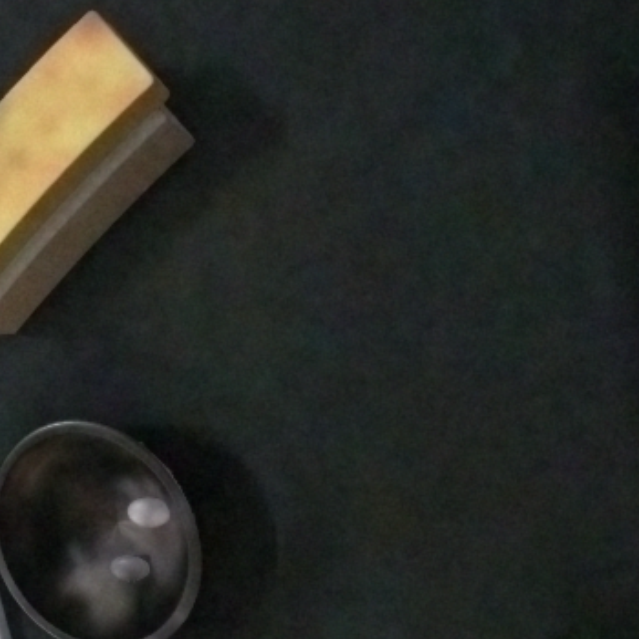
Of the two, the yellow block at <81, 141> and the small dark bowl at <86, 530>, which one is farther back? The small dark bowl.
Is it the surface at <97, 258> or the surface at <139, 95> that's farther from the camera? The surface at <97, 258>.
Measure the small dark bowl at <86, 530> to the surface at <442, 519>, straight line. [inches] About 3.7 inches.
